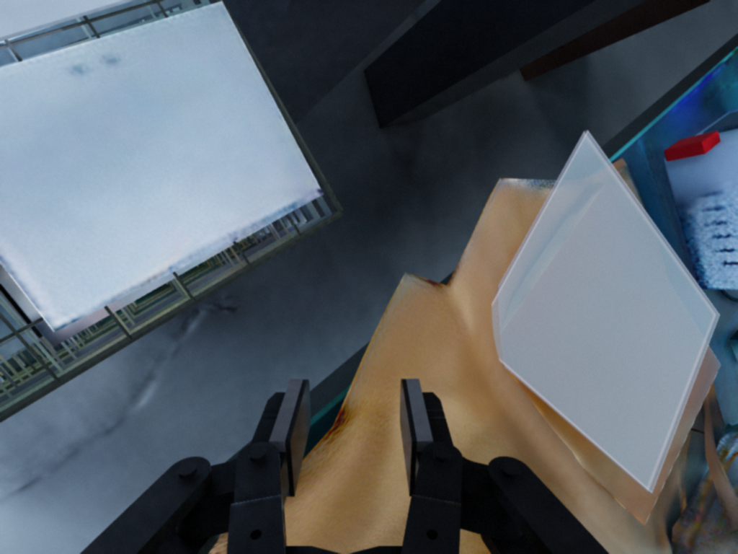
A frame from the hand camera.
### Distance from the end of the fingers to the white sheet located at x=89, y=198, please.
Distance from the claw tips to the white sheet located at x=89, y=198 is estimated at 268mm.

### Could you tell me the side and height adjustment to line the gripper up with pixel x=70, y=203?
Lining the jaws up with pixel x=70, y=203 requires a translation of 207mm left and 48mm up.

### How far off is the translucent sheet located at x=633, y=326 from the hand's fingertips?
The distance separating the translucent sheet located at x=633, y=326 from the fingertips is 256mm.

